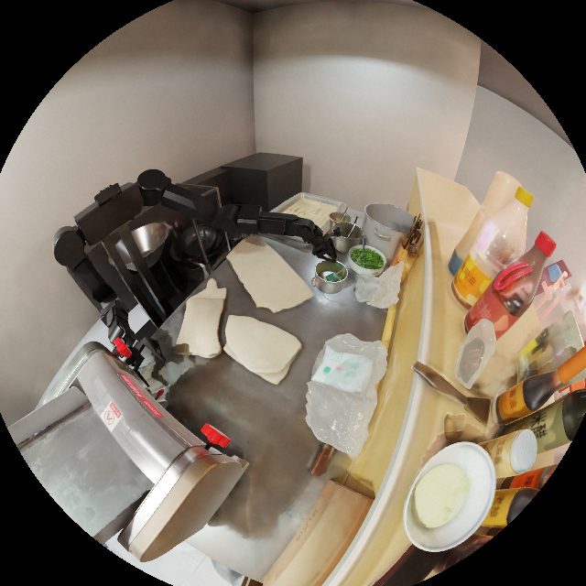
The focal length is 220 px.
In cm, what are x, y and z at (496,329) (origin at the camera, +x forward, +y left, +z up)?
(30.9, -42.4, -7.5)

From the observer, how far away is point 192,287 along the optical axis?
191.1 centimetres

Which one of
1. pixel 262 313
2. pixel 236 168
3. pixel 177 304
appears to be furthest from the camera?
pixel 236 168

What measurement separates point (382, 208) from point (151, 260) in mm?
1460

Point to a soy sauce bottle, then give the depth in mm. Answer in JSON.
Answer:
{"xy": [510, 406], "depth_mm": 213}

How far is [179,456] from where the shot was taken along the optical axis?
0.198 metres

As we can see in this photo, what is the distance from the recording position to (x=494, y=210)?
333 millimetres

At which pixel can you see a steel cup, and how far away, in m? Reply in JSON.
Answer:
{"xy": [320, 267], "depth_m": 0.901}

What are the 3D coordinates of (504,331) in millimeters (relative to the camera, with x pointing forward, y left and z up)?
(304, -451, -83)

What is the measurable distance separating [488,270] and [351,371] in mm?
453

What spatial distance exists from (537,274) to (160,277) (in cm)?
191.1

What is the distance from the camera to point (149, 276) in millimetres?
925

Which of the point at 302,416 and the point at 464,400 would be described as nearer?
the point at 464,400

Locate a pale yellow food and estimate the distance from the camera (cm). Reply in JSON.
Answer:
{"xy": [429, 495], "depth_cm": 16.2}

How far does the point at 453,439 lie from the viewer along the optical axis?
0.745 ft

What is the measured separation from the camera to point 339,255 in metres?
1.027

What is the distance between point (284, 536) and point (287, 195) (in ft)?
9.304

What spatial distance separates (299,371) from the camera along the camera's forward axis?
0.646 metres

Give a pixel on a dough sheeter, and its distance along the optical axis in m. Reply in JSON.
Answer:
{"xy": [155, 496], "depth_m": 0.147}

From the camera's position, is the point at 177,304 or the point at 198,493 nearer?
the point at 198,493

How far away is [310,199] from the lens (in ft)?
4.605

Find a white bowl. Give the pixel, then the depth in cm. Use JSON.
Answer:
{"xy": [463, 454], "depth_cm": 18.4}
